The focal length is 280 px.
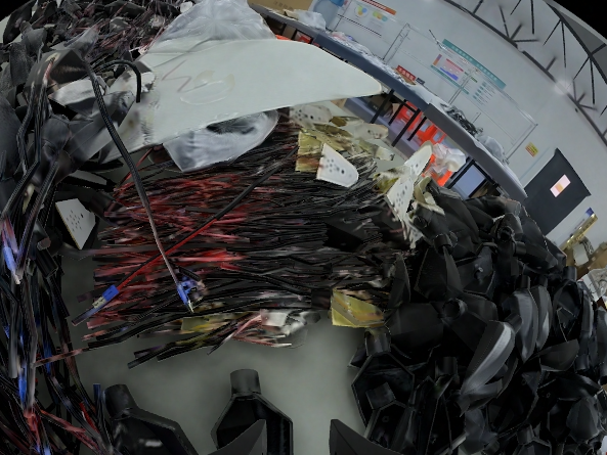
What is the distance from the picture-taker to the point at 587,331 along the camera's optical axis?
149 mm

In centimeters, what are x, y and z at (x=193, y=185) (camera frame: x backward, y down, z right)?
(-19.9, -3.3, -8.4)

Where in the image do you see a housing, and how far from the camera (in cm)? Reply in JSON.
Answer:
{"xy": [518, 396], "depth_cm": 16.3}

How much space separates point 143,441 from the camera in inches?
3.94

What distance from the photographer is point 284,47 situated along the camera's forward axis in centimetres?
31.0

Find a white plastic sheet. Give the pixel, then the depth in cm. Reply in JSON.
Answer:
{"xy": [290, 80], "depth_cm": 24.3}

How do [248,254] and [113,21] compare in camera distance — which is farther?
[113,21]

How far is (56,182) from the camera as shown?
0.102 m

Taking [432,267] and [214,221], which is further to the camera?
[432,267]

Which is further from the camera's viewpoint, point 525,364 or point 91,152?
point 525,364

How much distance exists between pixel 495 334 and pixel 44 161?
29.6 cm

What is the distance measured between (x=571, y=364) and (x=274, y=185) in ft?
1.127

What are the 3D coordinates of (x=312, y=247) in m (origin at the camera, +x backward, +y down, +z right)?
(-0.216, 0.016, 0.007)

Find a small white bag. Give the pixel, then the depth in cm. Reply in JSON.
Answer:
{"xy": [188, 153], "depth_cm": 17.2}

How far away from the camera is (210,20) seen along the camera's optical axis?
0.297 m

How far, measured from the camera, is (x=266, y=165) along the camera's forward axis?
20.1 cm

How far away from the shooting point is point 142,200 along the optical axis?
0.125 m

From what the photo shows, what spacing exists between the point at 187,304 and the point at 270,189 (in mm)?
117

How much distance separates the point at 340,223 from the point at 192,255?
116 mm

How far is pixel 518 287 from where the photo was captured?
206 millimetres
